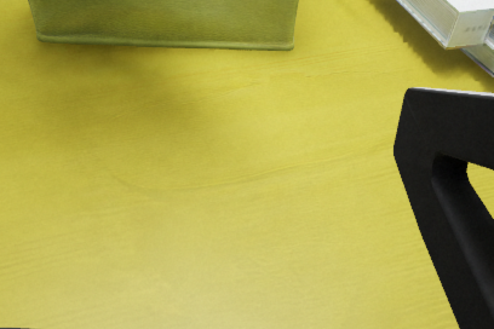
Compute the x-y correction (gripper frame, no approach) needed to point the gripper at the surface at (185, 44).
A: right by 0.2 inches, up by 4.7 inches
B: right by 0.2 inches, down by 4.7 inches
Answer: B
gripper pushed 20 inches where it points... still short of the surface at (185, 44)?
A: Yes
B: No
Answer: B
